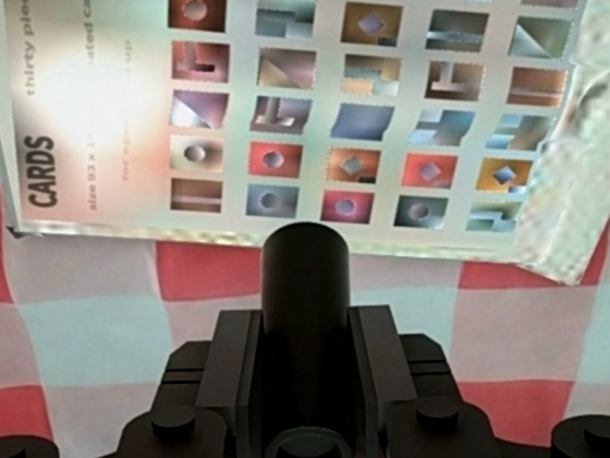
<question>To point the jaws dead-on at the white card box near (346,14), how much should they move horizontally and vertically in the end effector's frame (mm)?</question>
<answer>right by 9, then up by 53</answer>
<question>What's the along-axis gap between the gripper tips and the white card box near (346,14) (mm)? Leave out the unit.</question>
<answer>69</answer>
